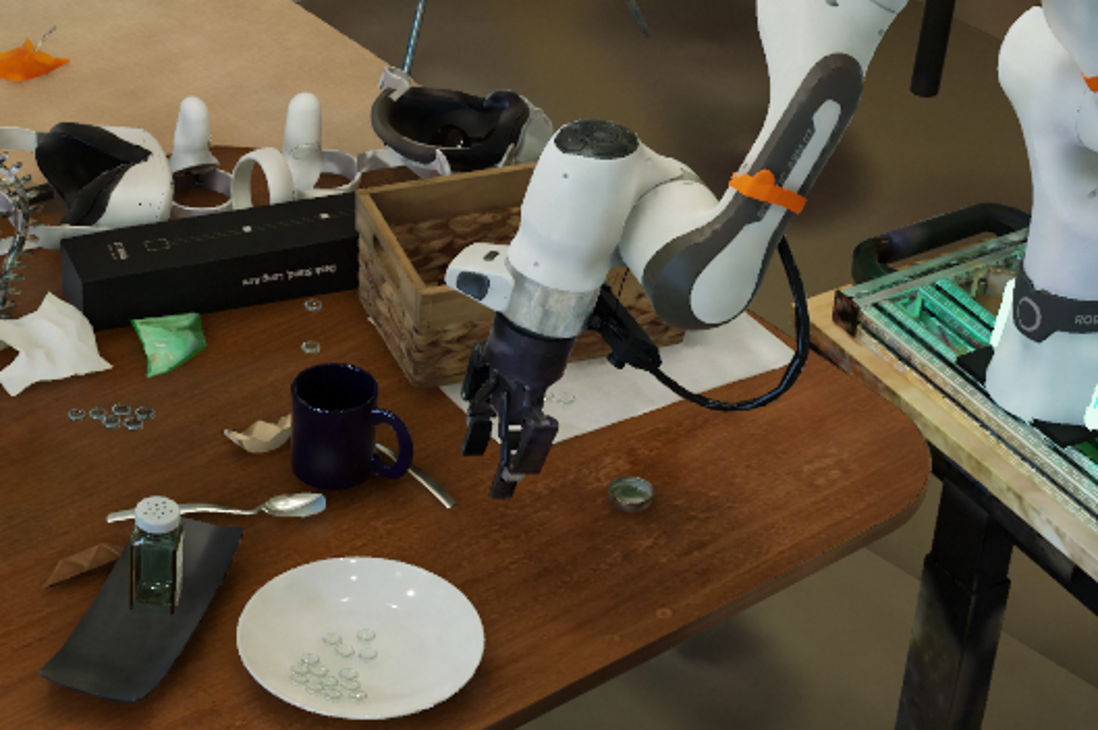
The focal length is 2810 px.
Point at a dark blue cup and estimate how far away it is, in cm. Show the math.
Position in the image: (347, 453)
Endpoints: (351, 365), (351, 489)
Size in pixels = 489 − 365 = 124 px
Physical size ≈ 11.8 cm
Distance = focal length × physical size / size in pixels = 2810 × 11.8 / 124 = 267.4 cm
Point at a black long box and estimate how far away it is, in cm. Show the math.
Position in the image: (142, 254)
Endpoints: (204, 216), (219, 310)
Size in pixels = √((219 − 204)² + (310 − 216)²) = 95 px
Physical size ≈ 10.2 cm
Distance = focal length × physical size / size in pixels = 2810 × 10.2 / 95 = 301.7 cm
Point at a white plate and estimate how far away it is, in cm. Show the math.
Position in the image: (428, 656)
Endpoints: (236, 638), (483, 638)
Size in pixels = 483 − 236 = 247 px
Physical size ≈ 21.8 cm
Distance = focal length × physical size / size in pixels = 2810 × 21.8 / 247 = 248.0 cm
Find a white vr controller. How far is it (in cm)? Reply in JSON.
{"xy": [241, 177], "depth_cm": 302.7}
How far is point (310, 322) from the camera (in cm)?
290.3
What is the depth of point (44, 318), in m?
2.84
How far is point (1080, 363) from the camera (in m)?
2.73
